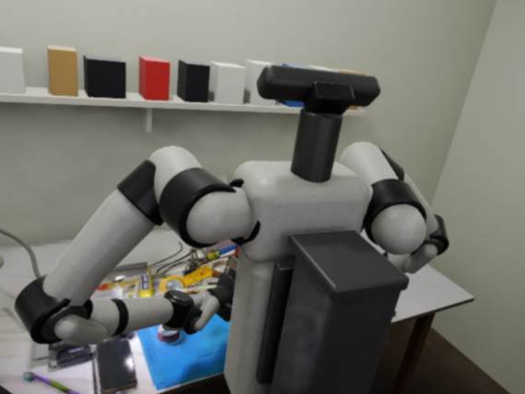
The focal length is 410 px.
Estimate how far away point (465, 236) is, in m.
2.180
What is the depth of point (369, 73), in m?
1.756
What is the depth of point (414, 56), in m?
1.835
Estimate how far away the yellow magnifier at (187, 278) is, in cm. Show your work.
Physical size ≈ 14.9 cm
Edge pixels: (162, 286), (212, 272)
Size in pixels = √((212 - 162)² + (286 - 272)²) = 52 px
Depth = focal length × physical size / size in pixels = 410 × 14.9 / 52 = 117.5 cm
